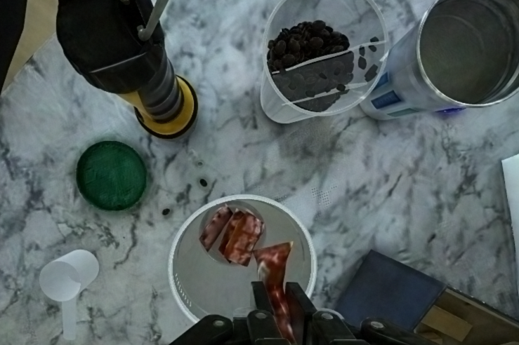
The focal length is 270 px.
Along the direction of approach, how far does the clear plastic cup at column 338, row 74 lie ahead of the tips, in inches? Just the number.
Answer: 2.6
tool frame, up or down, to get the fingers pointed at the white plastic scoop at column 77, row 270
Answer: down
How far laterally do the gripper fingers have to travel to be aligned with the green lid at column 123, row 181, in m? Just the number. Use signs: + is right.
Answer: -0.149
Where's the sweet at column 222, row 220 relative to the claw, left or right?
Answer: left
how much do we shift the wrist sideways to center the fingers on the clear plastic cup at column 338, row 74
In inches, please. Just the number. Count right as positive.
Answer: 2.3
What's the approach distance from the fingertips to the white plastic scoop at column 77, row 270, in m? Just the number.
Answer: 0.133
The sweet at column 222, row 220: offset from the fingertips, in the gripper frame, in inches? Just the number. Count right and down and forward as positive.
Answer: [-1.2, -0.6, 6.8]
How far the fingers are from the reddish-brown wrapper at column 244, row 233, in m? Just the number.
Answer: 0.160
